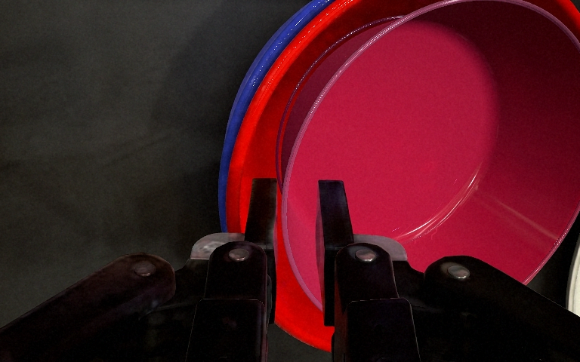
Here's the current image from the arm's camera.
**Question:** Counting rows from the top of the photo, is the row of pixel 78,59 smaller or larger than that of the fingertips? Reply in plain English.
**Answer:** The row number is smaller for pixel 78,59.

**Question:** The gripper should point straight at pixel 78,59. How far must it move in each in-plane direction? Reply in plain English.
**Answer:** 2.7 in left and 1.2 in up, roughly.

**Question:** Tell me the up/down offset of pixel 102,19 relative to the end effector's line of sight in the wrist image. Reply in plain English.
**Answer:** About 1.6 in up.

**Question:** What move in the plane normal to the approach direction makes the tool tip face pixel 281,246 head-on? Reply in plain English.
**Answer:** The offset is 0.2 in left and 1.7 in down.

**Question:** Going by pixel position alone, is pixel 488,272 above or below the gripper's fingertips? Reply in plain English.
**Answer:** Pixel 488,272 appears below the gripper's fingertips in the photo.

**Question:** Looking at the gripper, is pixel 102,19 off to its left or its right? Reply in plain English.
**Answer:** From what I can see, left.

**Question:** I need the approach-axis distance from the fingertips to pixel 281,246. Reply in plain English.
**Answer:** 2.0 in in the pointing direction.

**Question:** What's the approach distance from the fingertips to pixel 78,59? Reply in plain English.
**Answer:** About 1.8 in along the axis.

